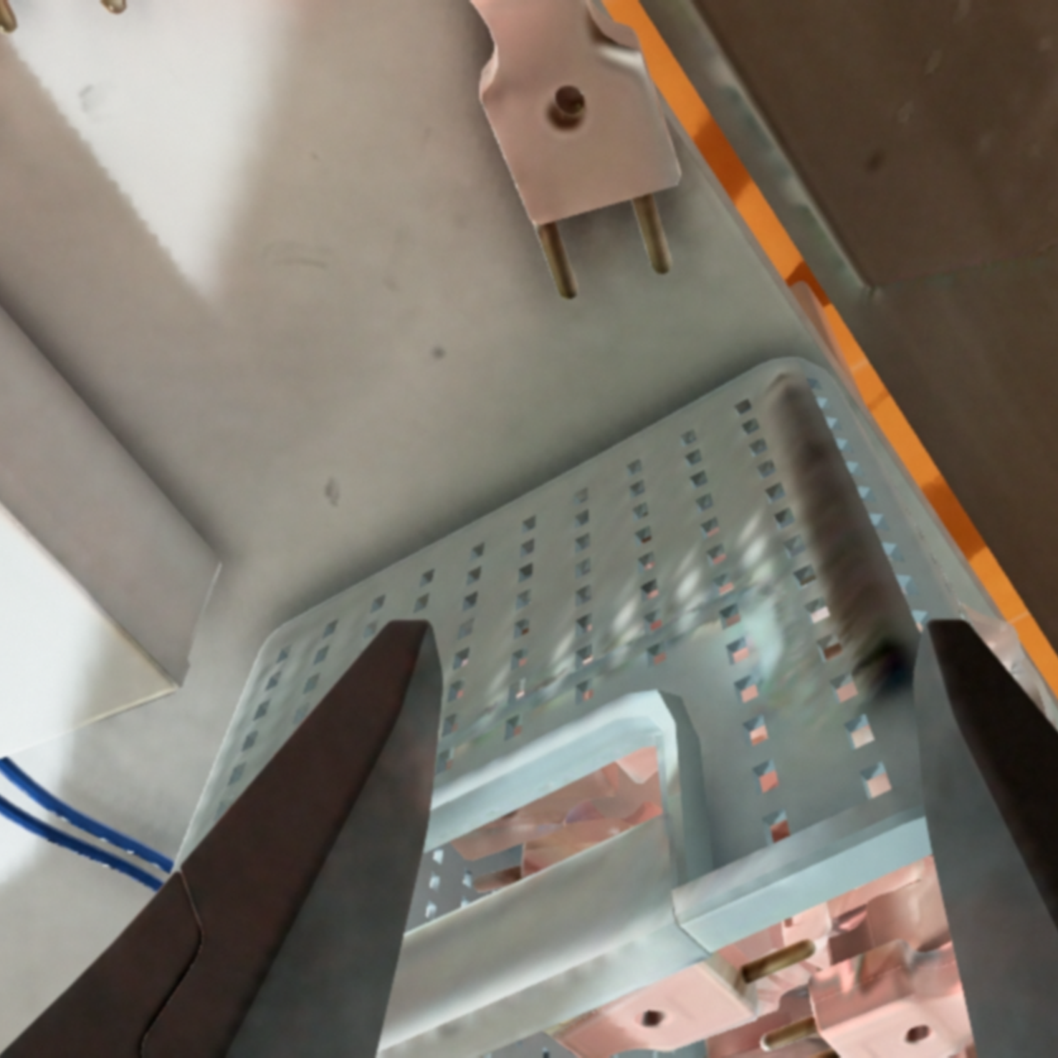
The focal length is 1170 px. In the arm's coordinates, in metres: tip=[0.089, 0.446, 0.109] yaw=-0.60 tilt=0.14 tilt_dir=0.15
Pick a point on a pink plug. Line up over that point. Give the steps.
Pink plug: at (548, 83)
Going straight down, the gripper lands at: (609, 178)
Offset right in the image ≈ -0.011 m
Offset up in the image ≈ 0.023 m
Image right, in the arm's axes = (cos(yaw), sin(yaw)) = (cos(-0.60), sin(-0.60)) = (0.825, -0.565)
Image up, in the arm's axes = (-sin(yaw), cos(yaw)) = (0.565, 0.825)
Move = offset right × image right + offset up × image up = -0.011 × (0.825, -0.565) + 0.023 × (0.565, 0.825) = (0.004, 0.025) m
Target = tip + move = (0.089, 0.446) + (0.004, 0.025) = (0.093, 0.471) m
Length of the move = √(0.004² + 0.025²) = 0.025 m
Lined up to begin with (within 0.02 m)? 0.025 ≥ 0.02, so no
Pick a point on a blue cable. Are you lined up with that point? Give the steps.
Blue cable: at (144, 878)
Going straight down, the gripper lands at: (609, 178)
Offset right in the image ≈ -0.135 m
Offset up in the image ≈ -0.184 m
Image right, in the arm's axes = (cos(yaw), sin(yaw)) = (cos(-0.60), sin(-0.60)) = (0.825, -0.565)
Image up, in the arm's axes = (-sin(yaw), cos(yaw)) = (0.565, 0.825)
Move = offset right × image right + offset up × image up = -0.135 × (0.825, -0.565) + (-0.184) × (0.565, 0.825) = (-0.215, -0.076) m
Target = tip + move = (0.089, 0.446) + (-0.215, -0.076) = (-0.126, 0.370) m
Length of the move = √((-0.215)² + (-0.076)²) = 0.228 m
Lined up (within 0.02 m)? 0.228 ≥ 0.02, so no
